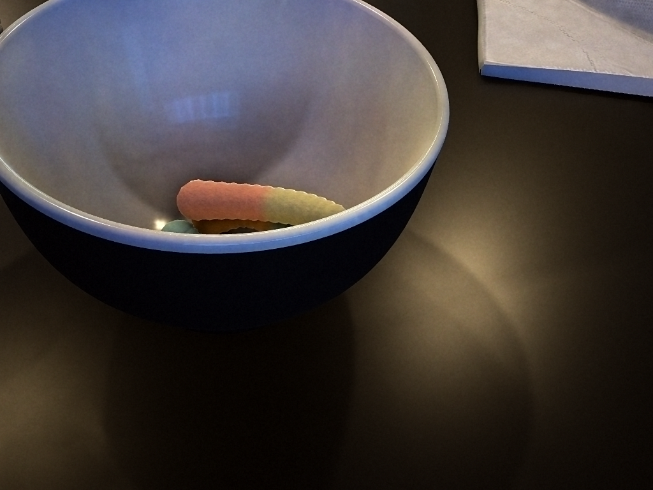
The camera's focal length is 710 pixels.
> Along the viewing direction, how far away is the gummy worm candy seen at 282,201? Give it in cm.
approximately 18.9 centimetres
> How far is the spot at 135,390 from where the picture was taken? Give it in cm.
approximately 18.3 centimetres
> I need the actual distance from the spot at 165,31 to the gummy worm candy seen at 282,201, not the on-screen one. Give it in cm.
approximately 6.8 centimetres
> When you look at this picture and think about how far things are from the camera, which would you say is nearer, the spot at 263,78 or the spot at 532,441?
the spot at 532,441
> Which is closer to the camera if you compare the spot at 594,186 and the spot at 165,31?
the spot at 165,31
